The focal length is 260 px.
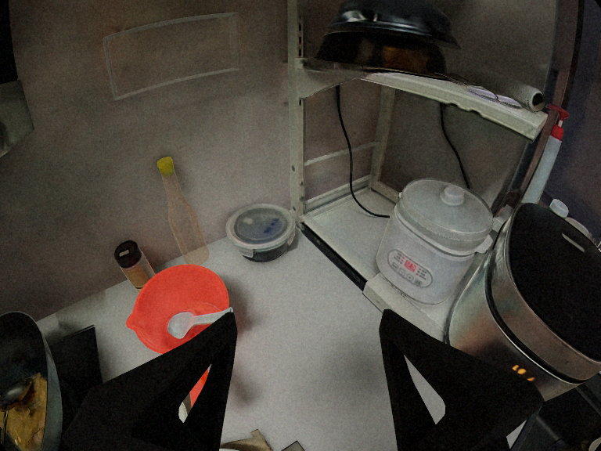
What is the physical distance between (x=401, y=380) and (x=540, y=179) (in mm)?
577

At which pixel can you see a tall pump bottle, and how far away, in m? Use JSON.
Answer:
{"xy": [548, 156], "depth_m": 0.339}

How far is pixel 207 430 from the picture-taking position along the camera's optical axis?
0.072 m

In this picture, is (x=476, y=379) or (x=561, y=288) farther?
(x=561, y=288)

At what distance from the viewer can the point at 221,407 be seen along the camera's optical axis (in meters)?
0.083

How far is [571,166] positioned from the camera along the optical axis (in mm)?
403

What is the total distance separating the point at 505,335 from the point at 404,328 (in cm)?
25.2

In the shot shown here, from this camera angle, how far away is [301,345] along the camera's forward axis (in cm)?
40.6

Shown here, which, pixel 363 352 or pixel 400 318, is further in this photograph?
pixel 363 352

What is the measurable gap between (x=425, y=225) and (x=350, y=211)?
35.6 centimetres

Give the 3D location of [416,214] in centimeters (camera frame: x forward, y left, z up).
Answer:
(34.8, -17.0, 1.7)

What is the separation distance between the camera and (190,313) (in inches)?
16.53

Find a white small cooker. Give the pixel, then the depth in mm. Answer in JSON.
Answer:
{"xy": [418, 264], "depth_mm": 376}

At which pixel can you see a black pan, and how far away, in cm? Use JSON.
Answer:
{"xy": [354, 34], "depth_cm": 28.6}

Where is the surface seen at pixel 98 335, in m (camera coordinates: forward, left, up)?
(0.379, 0.418, -0.228)

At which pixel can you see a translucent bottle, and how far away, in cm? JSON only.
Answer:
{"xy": [191, 237], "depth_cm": 48.2}

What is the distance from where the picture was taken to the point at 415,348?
72mm

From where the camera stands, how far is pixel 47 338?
1.112 feet

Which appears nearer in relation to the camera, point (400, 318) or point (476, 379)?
point (476, 379)

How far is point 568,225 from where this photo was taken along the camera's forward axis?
0.275 meters

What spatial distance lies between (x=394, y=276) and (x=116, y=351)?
1.809ft
